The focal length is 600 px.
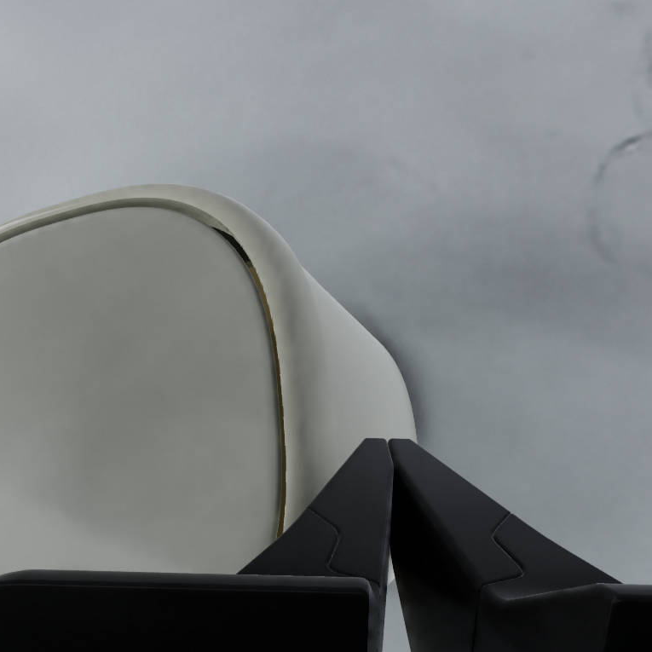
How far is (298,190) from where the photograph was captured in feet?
0.965

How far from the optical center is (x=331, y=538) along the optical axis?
0.069m

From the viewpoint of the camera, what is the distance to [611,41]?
26.0 cm

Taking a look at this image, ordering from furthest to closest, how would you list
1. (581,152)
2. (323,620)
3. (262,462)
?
(581,152)
(262,462)
(323,620)

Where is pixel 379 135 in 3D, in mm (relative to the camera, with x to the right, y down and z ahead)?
(25, -89, 287)

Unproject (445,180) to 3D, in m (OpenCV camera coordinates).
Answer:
(0.053, -0.064, 0.270)

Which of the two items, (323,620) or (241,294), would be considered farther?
(241,294)

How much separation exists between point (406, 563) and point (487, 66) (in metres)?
0.249

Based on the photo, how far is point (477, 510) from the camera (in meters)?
0.078

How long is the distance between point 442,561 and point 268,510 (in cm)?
5.5

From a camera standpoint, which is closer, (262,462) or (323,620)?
(323,620)

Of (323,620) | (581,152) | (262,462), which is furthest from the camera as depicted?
(581,152)

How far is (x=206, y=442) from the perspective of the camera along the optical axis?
0.420ft

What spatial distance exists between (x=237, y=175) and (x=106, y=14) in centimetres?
15.5

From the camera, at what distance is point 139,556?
12.7 centimetres

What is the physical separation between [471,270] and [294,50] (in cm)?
15.4

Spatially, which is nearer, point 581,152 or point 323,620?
point 323,620

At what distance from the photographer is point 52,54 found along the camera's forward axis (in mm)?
378

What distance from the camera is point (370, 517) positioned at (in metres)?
0.075

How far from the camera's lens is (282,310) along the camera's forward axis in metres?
0.130

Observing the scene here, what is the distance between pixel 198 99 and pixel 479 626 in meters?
0.321

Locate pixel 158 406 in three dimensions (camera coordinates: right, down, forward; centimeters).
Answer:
(-3.8, 1.8, 13.4)

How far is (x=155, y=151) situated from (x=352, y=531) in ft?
0.988
